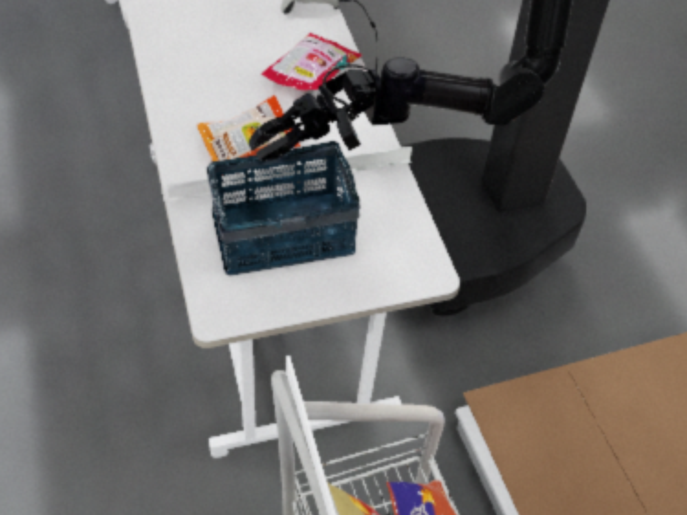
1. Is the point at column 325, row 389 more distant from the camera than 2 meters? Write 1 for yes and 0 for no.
1
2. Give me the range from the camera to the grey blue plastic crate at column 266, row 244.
1.92 meters.
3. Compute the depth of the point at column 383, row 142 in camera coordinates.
2.25 meters.
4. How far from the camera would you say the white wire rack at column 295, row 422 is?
1.10 meters.
